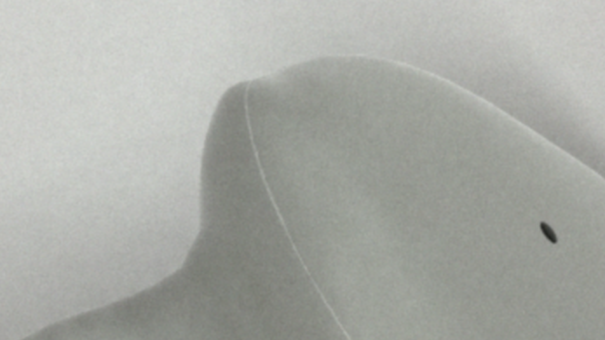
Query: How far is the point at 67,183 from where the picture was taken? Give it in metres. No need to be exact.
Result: 0.51 m
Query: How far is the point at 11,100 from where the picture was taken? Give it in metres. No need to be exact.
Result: 0.52 m
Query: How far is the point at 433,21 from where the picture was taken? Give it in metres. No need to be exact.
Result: 0.52 m
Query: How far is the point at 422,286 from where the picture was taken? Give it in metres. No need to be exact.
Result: 0.41 m
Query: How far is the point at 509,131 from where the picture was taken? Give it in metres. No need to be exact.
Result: 0.45 m
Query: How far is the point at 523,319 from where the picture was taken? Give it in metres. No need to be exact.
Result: 0.42 m
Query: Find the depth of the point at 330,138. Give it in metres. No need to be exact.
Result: 0.42 m
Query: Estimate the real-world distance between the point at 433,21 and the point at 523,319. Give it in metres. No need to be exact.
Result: 0.10 m
